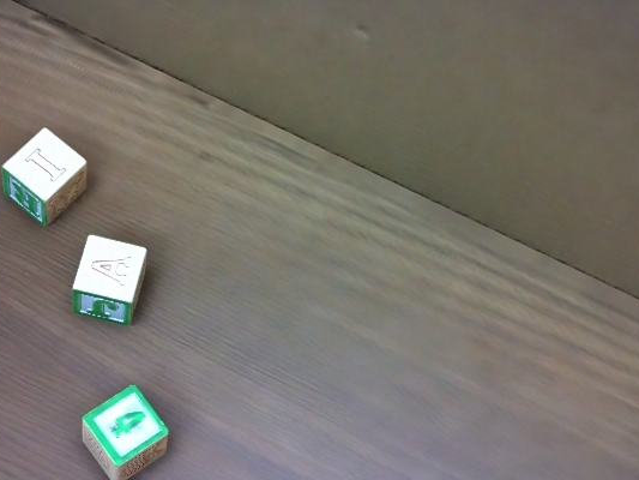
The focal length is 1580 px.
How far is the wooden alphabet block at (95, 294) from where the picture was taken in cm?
75.3
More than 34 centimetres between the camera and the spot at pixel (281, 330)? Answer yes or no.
yes
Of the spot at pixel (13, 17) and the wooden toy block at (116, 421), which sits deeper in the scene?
spot at pixel (13, 17)
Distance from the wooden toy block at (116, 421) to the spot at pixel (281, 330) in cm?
10.5
